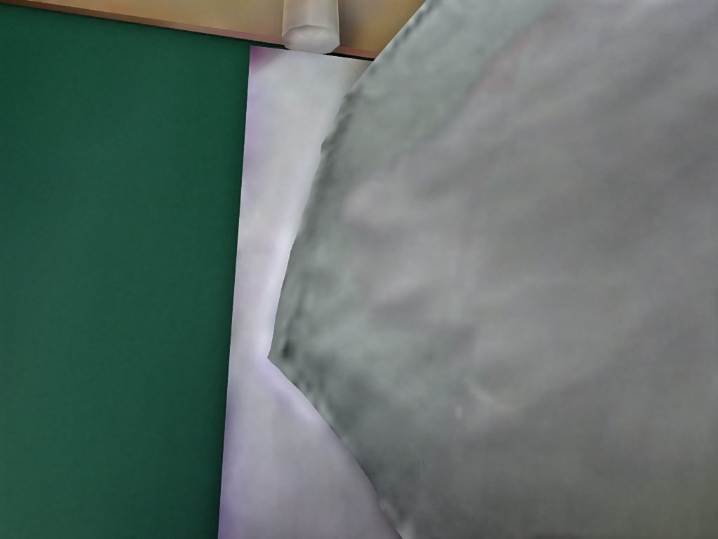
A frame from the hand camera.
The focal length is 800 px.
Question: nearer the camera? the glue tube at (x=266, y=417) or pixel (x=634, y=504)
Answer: Pixel (x=634, y=504)

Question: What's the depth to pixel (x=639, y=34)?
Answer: 5 inches

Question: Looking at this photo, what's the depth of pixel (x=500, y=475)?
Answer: 4 inches

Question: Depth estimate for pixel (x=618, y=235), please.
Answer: 4 inches

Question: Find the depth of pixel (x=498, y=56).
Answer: 6 inches

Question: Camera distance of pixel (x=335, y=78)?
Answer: 6 inches

